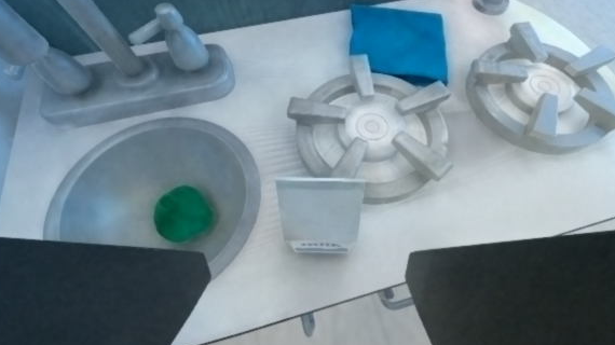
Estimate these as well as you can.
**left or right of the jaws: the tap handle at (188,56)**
Left.

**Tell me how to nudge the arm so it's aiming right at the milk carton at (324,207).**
0.005 metres to the right and 0.003 metres up.

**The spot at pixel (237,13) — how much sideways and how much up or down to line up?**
0.093 metres to the left and 0.116 metres up.

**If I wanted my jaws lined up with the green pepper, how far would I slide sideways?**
0.126 metres to the left.

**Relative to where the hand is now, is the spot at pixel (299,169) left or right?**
Left.

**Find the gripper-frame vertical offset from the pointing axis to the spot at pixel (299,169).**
0.013 metres down.

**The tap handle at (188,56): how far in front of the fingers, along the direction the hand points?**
~0.173 metres.

